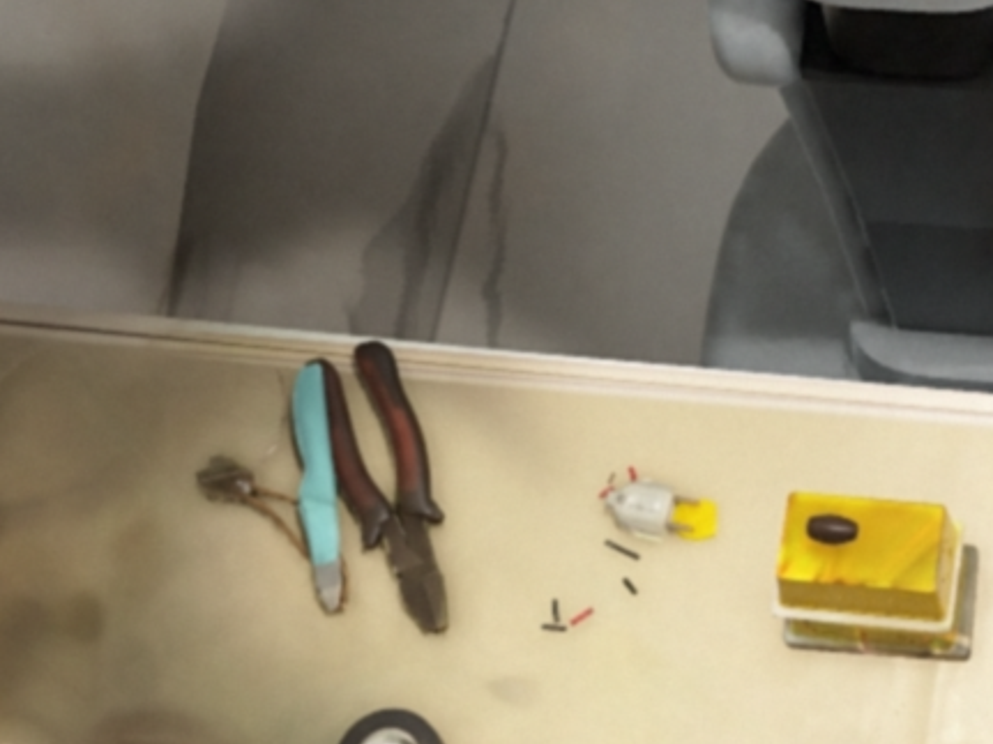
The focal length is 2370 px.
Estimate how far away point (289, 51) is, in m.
2.741
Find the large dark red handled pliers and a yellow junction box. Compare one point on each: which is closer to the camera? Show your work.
Large dark red handled pliers: at (360, 487), depth ≈ 152.5 cm
Yellow junction box: at (842, 556), depth ≈ 137.6 cm
Comparison: 137.6 < 152.5
Answer: yellow junction box
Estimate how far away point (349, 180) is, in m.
2.656
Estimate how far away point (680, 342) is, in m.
2.521
